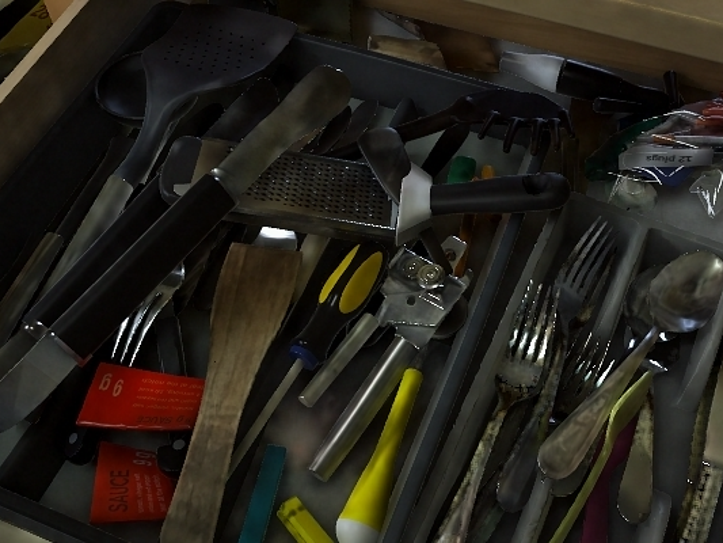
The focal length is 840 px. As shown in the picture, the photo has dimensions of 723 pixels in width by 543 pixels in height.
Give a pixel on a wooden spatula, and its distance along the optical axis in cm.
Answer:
(246, 333), 52.0 cm

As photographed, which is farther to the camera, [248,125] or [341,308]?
[248,125]

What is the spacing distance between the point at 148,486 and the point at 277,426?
8.3 cm

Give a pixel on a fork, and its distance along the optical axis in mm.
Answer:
(167, 287), 528 mm

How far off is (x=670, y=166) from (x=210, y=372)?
350 mm

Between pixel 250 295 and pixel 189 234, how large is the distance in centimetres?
5.5

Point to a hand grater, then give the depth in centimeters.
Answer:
(346,189), 57.1 centimeters

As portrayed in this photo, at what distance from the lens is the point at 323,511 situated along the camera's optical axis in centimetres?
49.0

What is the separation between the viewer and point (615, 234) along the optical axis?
1.861ft

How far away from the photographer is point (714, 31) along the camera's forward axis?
0.452 meters

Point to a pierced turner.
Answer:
[186,67]

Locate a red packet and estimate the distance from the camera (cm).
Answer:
(129, 406), 50.2 cm

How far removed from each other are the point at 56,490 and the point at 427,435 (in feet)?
0.741

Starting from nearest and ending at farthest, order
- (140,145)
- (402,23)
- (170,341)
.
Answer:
(170,341) < (140,145) < (402,23)

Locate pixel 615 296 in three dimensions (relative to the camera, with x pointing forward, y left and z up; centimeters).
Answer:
(53.5, -16.2, -1.6)

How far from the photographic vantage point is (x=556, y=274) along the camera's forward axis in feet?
1.826

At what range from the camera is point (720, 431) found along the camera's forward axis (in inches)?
19.64

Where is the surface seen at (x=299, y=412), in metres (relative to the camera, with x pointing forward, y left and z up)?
(0.522, 0.039, -0.087)

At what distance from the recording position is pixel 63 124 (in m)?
0.616

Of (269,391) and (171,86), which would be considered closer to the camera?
(269,391)

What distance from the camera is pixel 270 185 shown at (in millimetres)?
561

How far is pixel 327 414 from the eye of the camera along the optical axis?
522mm
